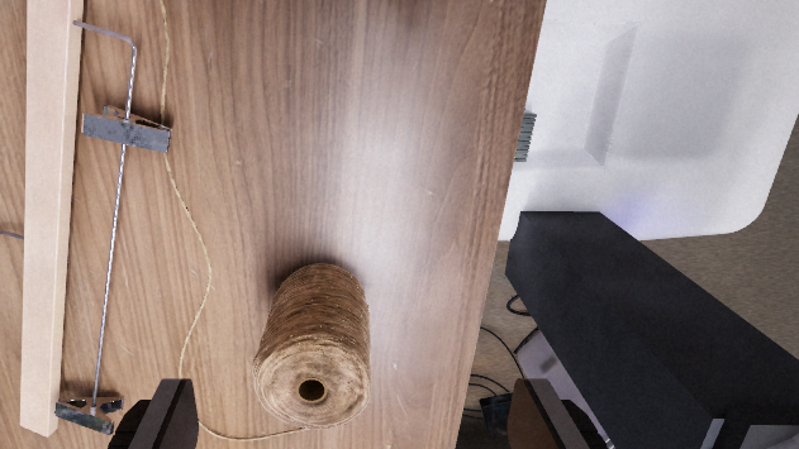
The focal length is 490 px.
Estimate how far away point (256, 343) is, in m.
0.388
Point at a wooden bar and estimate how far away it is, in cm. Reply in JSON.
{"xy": [47, 199], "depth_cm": 32.0}
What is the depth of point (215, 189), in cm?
33.5
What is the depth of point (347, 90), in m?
0.306
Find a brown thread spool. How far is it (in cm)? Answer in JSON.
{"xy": [305, 353], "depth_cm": 26.7}
